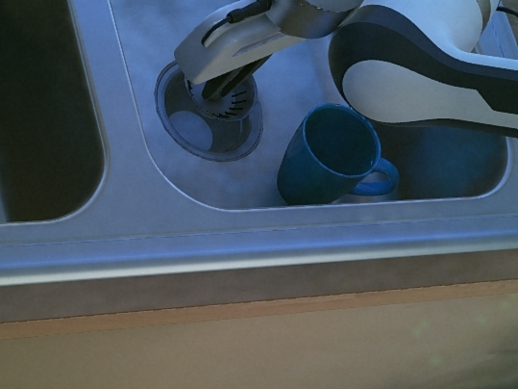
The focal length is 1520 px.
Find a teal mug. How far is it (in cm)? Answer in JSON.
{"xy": [312, 168], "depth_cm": 139.6}
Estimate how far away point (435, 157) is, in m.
1.441
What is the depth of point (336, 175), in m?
1.389
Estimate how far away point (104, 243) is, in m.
1.128
